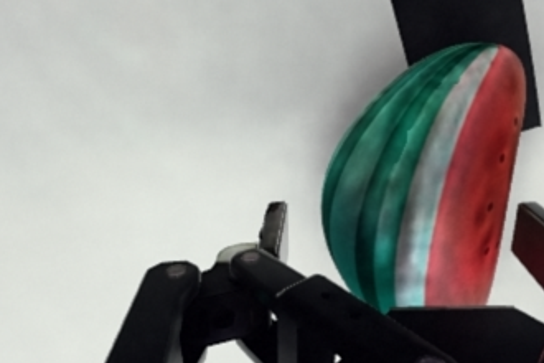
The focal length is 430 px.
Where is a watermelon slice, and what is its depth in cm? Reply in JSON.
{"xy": [384, 177], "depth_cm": 13.9}
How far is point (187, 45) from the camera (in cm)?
17.8
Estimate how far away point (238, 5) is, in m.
0.17
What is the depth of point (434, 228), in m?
0.14
